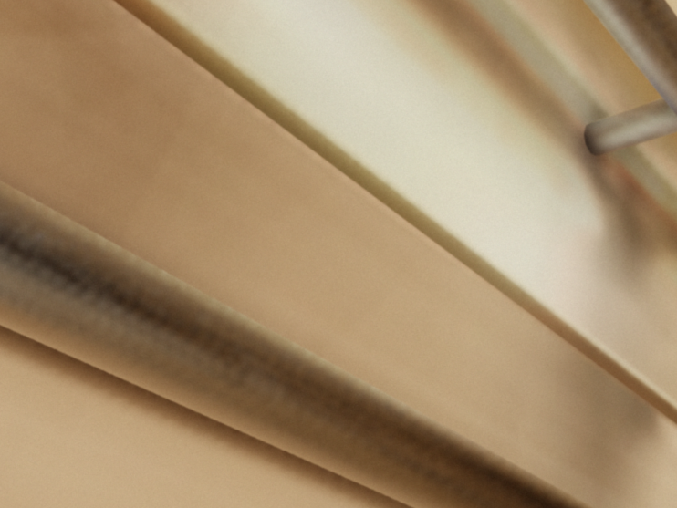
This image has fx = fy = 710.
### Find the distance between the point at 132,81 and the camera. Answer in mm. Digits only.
113

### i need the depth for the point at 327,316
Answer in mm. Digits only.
125

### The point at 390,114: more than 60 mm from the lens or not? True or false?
True

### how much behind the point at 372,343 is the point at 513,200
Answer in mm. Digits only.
29

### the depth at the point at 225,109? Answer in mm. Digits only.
121

